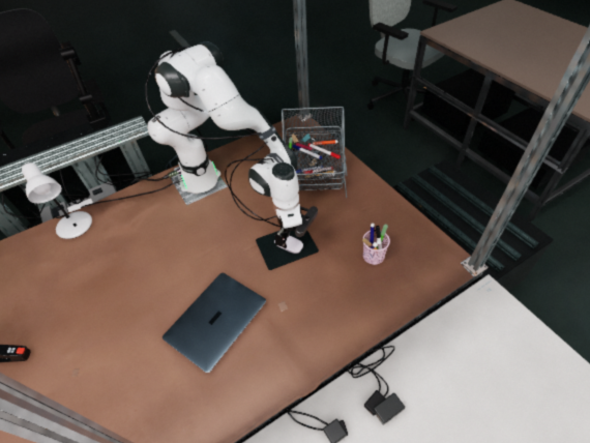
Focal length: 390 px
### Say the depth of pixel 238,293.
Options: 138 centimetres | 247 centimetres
138 centimetres

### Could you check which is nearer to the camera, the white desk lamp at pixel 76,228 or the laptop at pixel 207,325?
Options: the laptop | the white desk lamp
the laptop

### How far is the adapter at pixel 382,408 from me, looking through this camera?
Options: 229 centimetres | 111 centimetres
111 centimetres

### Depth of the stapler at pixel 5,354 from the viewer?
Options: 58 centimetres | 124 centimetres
124 centimetres

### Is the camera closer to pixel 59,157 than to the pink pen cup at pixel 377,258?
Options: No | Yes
No

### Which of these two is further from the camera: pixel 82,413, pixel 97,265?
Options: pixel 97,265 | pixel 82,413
pixel 97,265

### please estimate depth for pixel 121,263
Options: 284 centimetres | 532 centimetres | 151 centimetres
151 centimetres

